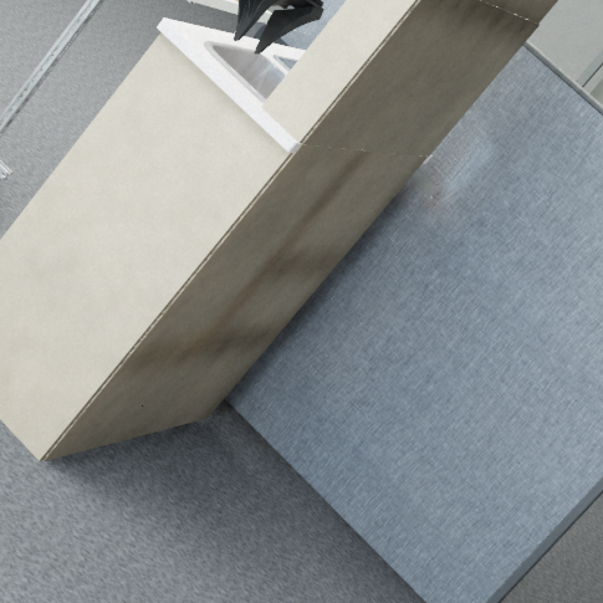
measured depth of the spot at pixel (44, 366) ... 2.68 m
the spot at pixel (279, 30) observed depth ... 2.67 m
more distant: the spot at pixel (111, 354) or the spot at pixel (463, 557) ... the spot at pixel (463, 557)
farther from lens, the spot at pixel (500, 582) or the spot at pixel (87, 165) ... the spot at pixel (500, 582)
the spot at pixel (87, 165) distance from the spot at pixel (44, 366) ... 0.31 m
